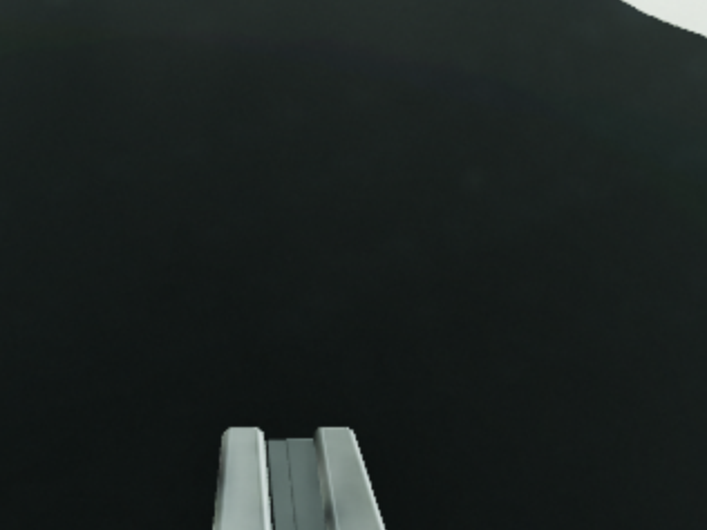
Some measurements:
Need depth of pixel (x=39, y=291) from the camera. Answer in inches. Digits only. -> 9.3
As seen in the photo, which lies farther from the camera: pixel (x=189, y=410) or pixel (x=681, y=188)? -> pixel (x=681, y=188)
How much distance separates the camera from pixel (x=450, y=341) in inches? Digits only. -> 9.2
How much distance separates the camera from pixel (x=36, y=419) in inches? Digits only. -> 8.5
